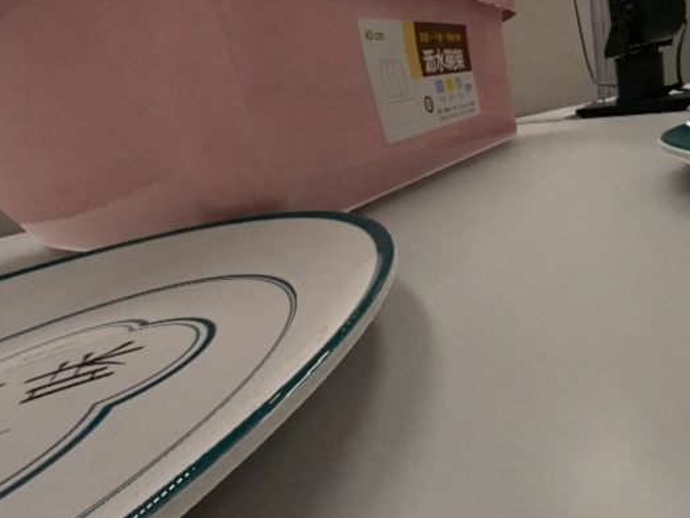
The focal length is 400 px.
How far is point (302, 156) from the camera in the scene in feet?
0.684

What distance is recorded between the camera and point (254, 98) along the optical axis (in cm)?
19.0

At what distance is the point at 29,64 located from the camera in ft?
0.750

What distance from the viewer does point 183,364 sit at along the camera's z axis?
10.9cm

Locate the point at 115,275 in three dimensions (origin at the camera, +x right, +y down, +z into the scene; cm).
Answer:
(-7.7, 0.2, 18.7)

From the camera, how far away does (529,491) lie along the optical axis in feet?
0.170

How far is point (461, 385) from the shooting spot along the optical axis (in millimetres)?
76

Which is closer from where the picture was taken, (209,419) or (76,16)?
(209,419)

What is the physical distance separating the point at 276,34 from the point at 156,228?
11.2 cm

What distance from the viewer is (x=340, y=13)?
0.218 m

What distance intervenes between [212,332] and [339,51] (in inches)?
6.72

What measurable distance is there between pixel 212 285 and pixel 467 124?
255 mm

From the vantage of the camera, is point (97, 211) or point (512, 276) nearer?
point (512, 276)

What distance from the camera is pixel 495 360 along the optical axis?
78mm

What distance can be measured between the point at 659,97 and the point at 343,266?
53.4cm

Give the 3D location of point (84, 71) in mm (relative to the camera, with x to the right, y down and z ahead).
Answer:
(-102, -84, 207)
